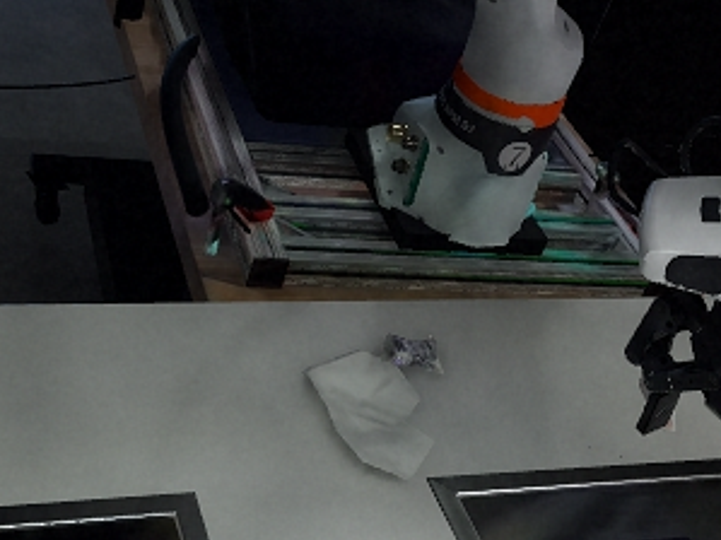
How far does the white crumpled paper located at (379,403) lie from the point of view of this shot?
Answer:
90.8 cm.
The point at (411,307) is how far from the camera?
Answer:
102.9 cm.
Range to the point at (522,206)?
Answer:
125.1 cm.
